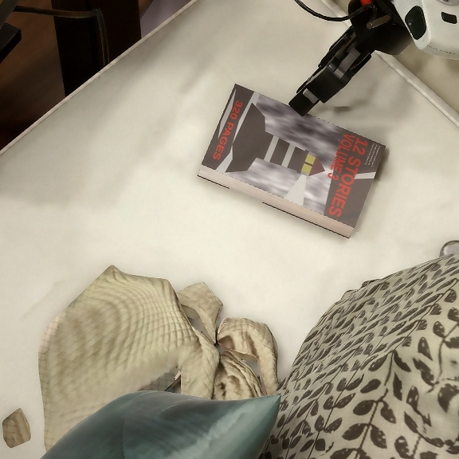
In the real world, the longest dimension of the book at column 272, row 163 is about 17 centimetres.
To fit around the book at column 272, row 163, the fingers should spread 11 centimetres.
